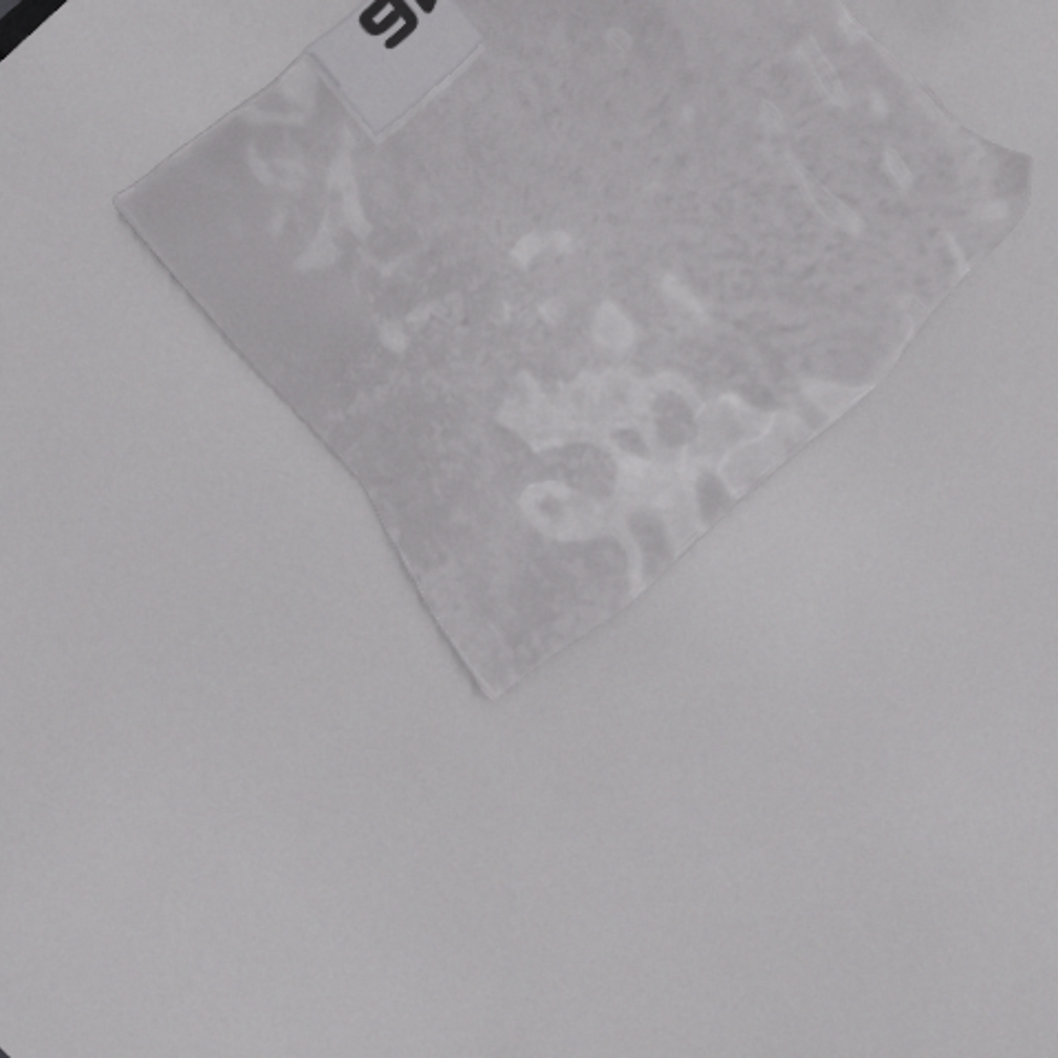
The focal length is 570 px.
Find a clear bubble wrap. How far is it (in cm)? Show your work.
Position in the image: (543, 309)
Endpoints: (322, 440), (859, 19)
Size in the image = sqrt((859 - 322)**2 + (440 - 19)**2) = 682 px
Physical size ~ 24.7 cm
Depth = focal length * physical size / size in the image = 570 * 24.7 / 682 = 20.6 cm
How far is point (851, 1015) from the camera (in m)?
0.190
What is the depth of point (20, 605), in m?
0.188
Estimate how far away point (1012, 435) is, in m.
0.203
